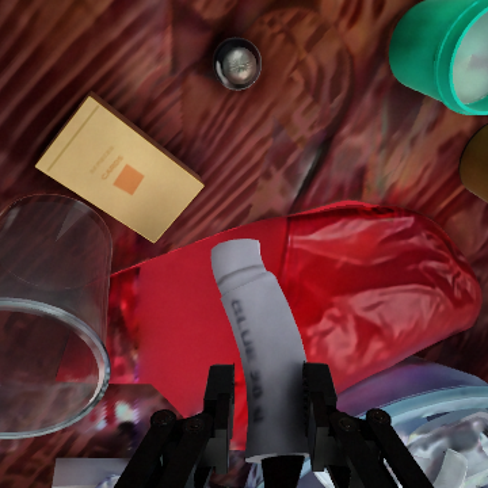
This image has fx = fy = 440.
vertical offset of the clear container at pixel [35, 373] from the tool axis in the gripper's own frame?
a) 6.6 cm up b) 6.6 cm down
b)
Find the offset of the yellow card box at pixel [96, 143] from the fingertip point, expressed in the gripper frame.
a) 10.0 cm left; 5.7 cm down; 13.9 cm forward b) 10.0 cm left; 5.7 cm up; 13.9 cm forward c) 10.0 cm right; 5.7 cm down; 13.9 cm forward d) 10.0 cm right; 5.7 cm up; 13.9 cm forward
b)
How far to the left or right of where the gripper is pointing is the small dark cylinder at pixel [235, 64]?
1.7 cm left
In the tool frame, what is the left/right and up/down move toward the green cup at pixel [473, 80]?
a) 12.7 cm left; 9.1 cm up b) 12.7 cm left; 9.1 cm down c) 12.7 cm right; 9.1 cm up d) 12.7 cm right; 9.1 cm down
c)
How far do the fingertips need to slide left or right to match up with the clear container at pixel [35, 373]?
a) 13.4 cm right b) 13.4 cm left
b)
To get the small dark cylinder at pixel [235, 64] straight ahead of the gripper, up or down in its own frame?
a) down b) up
b)
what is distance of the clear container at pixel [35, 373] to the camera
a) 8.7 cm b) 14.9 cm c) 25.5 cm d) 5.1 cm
c)
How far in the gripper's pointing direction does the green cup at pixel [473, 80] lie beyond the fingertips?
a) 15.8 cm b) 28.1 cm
a)
